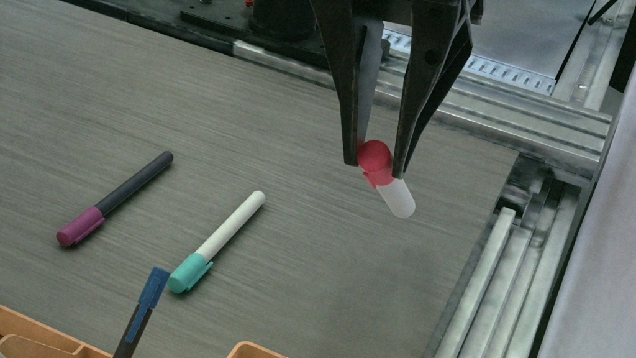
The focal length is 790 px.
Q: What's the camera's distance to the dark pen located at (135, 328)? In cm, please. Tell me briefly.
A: 32.0 cm, roughly.
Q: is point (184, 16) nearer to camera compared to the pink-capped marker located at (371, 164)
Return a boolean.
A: False
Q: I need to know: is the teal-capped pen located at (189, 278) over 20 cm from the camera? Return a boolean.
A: True
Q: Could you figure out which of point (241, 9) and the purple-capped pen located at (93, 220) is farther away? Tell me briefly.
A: Point (241, 9).
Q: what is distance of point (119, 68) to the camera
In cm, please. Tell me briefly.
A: Maybe 68.1 cm.
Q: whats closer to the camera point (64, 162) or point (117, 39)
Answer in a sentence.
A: Point (64, 162) is nearer.
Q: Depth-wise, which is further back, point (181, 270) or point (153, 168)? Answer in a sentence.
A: It's point (153, 168).
